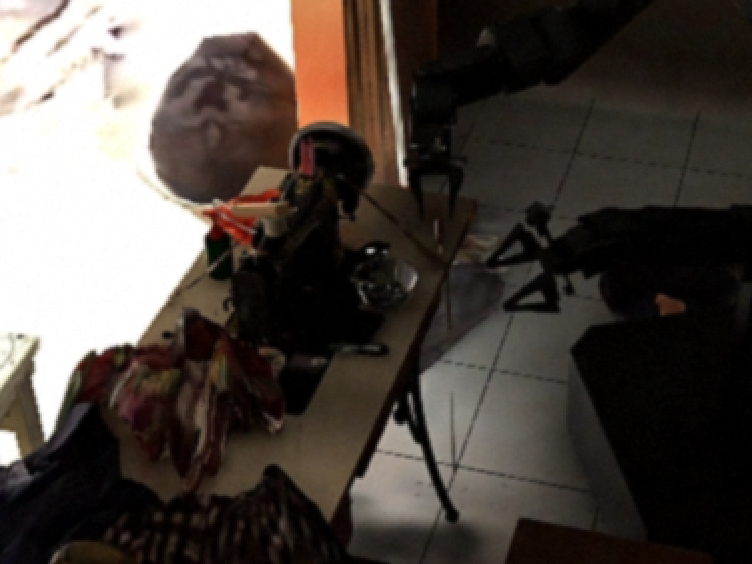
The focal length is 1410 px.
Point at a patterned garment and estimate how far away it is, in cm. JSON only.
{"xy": [173, 396], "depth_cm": 184.1}
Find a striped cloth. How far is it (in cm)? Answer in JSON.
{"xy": [195, 540], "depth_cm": 167.8}
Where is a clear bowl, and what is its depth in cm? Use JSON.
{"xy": [386, 263], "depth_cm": 218.0}
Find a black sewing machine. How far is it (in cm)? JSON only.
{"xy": [275, 294], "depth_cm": 196.7}
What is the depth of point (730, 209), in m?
2.089
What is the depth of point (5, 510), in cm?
182.5
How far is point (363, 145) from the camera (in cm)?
217.3
